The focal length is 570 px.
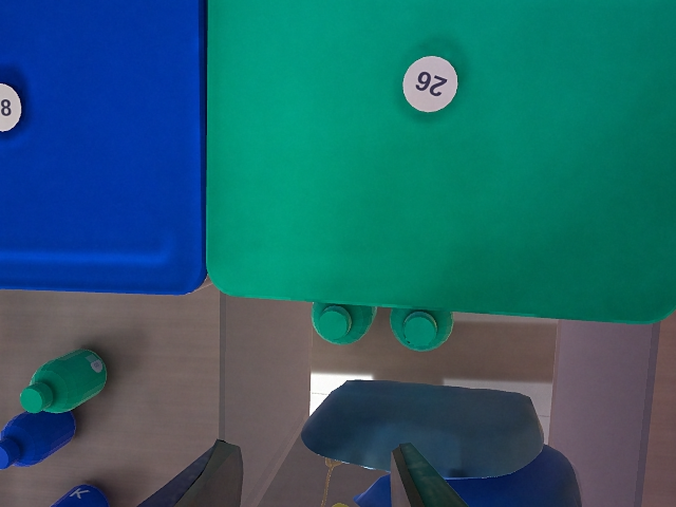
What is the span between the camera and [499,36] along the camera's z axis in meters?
0.14

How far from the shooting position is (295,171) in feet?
0.49

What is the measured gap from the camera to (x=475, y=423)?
20.9 cm

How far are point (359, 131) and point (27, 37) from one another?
0.10m

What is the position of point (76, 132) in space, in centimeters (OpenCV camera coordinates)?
(-7.3, -3.4, 16.1)

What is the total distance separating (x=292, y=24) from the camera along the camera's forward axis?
0.14m

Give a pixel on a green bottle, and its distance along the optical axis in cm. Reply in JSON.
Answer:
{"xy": [80, 383], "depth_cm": 27.8}

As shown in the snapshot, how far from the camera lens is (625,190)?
135mm

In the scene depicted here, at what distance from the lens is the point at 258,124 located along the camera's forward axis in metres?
0.15

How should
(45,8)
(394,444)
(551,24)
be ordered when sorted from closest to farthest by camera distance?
(551,24) → (45,8) → (394,444)

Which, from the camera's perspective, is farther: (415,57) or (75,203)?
(75,203)

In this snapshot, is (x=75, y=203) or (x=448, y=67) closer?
(x=448, y=67)

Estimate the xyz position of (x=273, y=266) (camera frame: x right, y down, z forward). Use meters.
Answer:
(-0.017, 0.004, 0.153)

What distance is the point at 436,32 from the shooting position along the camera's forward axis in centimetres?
13.9

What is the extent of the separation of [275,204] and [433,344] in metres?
0.11

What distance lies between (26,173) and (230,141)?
63 millimetres

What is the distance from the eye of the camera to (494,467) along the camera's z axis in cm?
19.0

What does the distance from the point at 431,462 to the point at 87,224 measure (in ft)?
0.43
